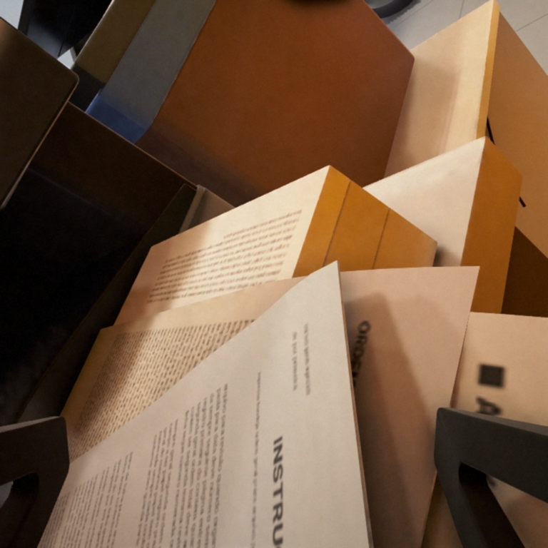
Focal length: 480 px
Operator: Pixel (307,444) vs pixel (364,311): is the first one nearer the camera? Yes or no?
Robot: Yes.
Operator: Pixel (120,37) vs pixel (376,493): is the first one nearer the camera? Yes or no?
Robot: No.
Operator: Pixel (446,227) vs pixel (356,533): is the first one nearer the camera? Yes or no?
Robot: No.
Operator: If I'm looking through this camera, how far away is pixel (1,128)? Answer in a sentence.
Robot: I'd say 307 millimeters.
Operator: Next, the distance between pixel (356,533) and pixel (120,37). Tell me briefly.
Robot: 494 millimeters
